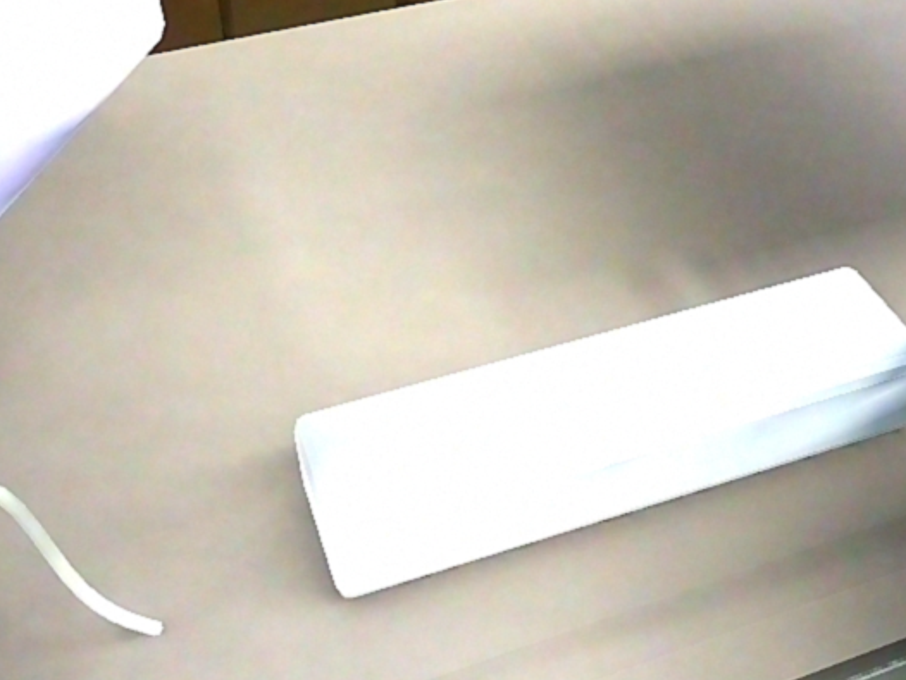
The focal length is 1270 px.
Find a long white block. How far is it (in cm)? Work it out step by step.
Position in the image: (428, 450)
Endpoints: (590, 337), (643, 507)
Apparent span = √((643 − 590)² + (507 − 337)²) = 178 px
True span ≈ 6.8 cm
Distance = focal length × true span / apparent span = 1270 × 6.8 / 178 = 48.5 cm
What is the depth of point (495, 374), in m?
0.483
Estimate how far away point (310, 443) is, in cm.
45.8
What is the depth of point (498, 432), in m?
0.461
